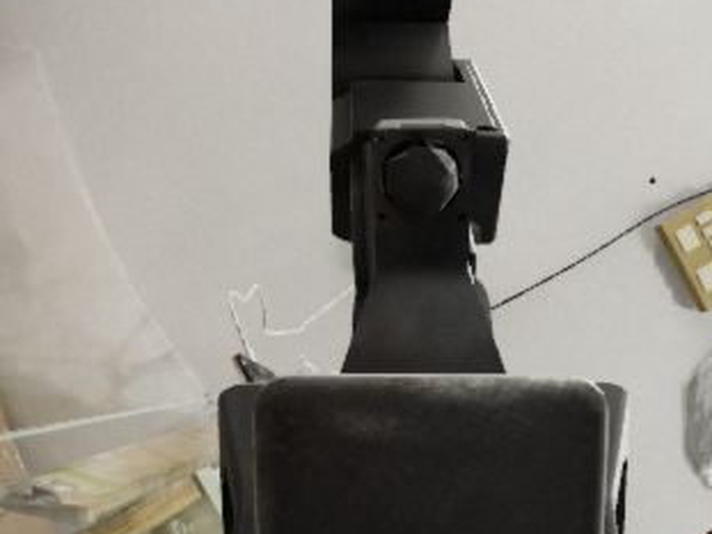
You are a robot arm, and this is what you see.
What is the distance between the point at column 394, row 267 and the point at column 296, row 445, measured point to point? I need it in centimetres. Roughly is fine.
Straight line: 10 cm.
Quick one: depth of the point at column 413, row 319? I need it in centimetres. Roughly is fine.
Close to 18 cm.
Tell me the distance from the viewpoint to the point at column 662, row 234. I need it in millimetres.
The point at column 662, row 234 sits about 1215 mm away.
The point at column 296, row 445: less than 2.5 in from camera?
no
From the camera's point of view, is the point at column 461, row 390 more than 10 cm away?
no
